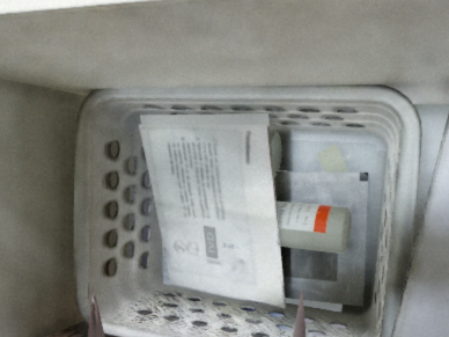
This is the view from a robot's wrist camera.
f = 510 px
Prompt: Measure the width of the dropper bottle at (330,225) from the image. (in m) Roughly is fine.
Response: 0.02 m.

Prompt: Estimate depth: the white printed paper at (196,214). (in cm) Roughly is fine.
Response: 28 cm.

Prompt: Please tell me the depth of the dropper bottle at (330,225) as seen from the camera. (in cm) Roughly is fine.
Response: 24 cm.

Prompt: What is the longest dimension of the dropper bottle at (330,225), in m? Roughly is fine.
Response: 0.04 m.

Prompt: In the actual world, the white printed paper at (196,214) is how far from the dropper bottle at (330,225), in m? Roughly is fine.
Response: 0.07 m.

